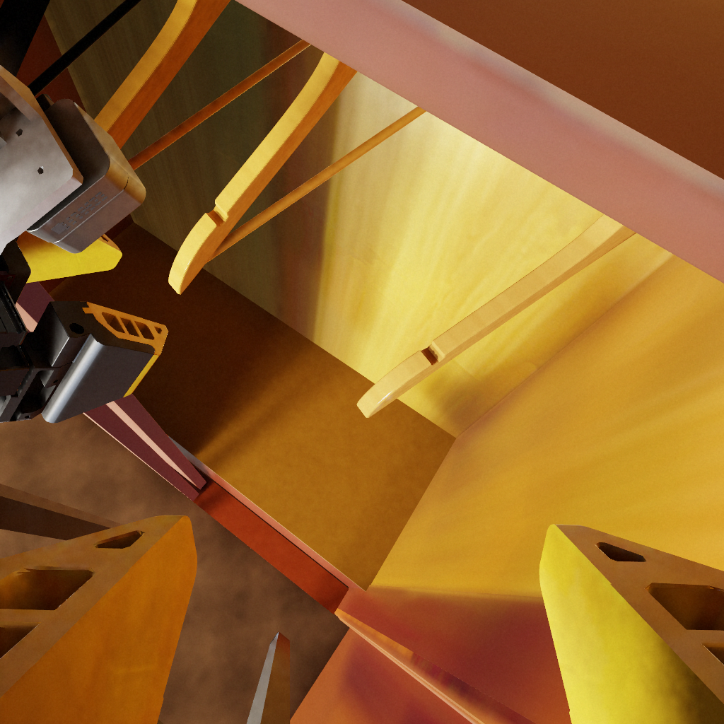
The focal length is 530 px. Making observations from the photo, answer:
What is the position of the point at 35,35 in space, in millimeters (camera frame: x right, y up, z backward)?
(-638, 638, -1035)

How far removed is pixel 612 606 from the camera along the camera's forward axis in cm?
7.0

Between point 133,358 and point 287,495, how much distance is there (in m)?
1.179

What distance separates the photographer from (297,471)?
1.399 meters

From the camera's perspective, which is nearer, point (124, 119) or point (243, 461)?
point (124, 119)

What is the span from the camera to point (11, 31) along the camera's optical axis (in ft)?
1.287

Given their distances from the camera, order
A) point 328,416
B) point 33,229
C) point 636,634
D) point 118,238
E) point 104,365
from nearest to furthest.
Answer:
point 636,634 → point 33,229 → point 104,365 → point 328,416 → point 118,238

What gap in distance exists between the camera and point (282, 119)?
385 mm

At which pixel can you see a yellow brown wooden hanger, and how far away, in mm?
(240,189), 393 mm

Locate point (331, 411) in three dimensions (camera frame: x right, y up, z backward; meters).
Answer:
(-0.084, -0.137, -1.474)

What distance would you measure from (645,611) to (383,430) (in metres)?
1.418

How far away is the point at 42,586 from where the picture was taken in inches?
2.91

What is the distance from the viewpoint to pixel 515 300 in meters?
0.366

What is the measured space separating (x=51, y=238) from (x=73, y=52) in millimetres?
376

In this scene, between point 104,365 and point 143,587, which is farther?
point 104,365

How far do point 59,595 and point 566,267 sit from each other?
34.8 centimetres

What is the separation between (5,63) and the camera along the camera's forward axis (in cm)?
39.8

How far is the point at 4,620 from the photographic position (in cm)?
6.0
